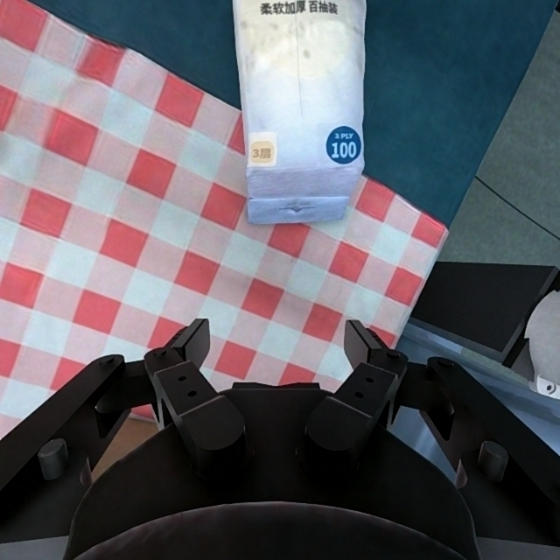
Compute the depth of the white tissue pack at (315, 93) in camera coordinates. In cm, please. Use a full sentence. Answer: From where the picture was taken, the white tissue pack at (315, 93) is about 17.6 centimetres away.
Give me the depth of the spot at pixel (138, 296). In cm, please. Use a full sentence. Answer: Relative to the camera, the spot at pixel (138, 296) sits at a depth of 26.7 centimetres.
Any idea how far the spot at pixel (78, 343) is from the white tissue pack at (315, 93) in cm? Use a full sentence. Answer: The actual distance between the spot at pixel (78, 343) and the white tissue pack at (315, 93) is close to 33.7 centimetres.
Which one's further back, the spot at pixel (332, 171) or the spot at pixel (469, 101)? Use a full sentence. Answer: Seen from the camera, of the spot at pixel (332, 171) and the spot at pixel (469, 101) the further one is the spot at pixel (469, 101).
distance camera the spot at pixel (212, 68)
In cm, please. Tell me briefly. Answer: The spot at pixel (212, 68) sits 25.2 centimetres from the camera.
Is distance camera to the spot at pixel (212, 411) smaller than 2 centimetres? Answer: no
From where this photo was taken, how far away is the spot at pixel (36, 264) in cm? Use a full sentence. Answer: Measured from the camera, the spot at pixel (36, 264) is 25.2 centimetres away.
